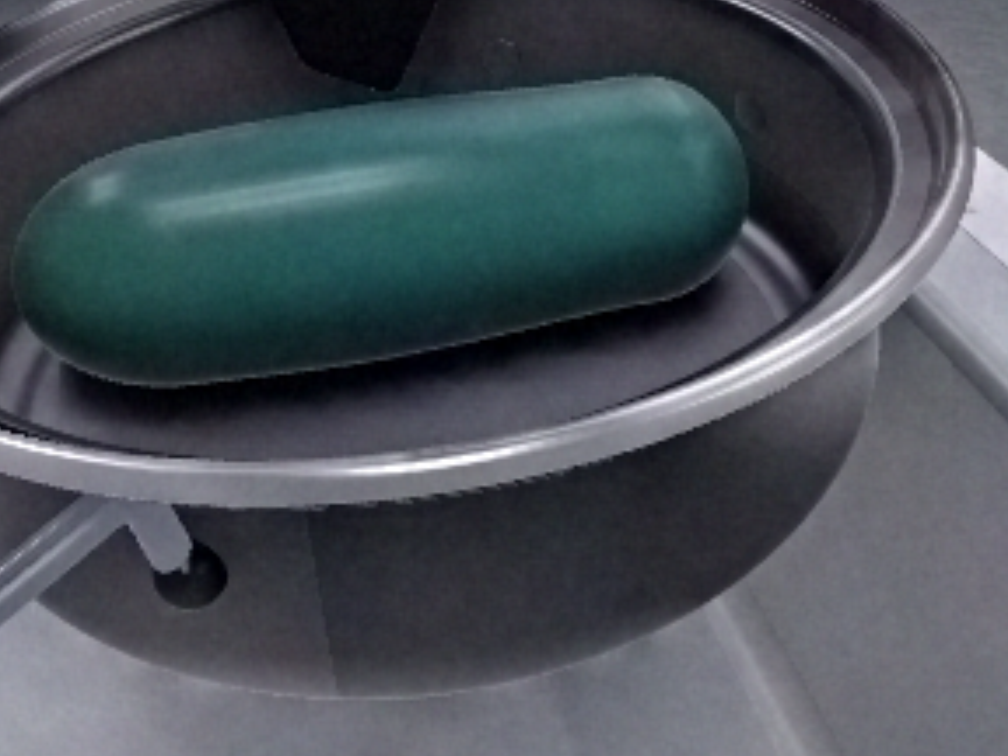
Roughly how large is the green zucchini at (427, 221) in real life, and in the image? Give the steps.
True span ≈ 6.7 cm
Edge pixels: (14, 291), (745, 169)
Apparent span = √((745 − 14)² + (291 − 169)²) = 741 px
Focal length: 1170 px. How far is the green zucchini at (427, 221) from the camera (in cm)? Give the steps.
Depth = focal length × true span / apparent span = 1170 × 6.7 / 741 = 10.6 cm
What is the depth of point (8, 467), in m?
0.064
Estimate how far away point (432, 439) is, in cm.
10.5
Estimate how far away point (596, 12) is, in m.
0.131
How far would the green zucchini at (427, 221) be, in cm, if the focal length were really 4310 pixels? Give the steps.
Depth = focal length × true span / apparent span = 4310 × 6.7 / 741 = 39.0 cm
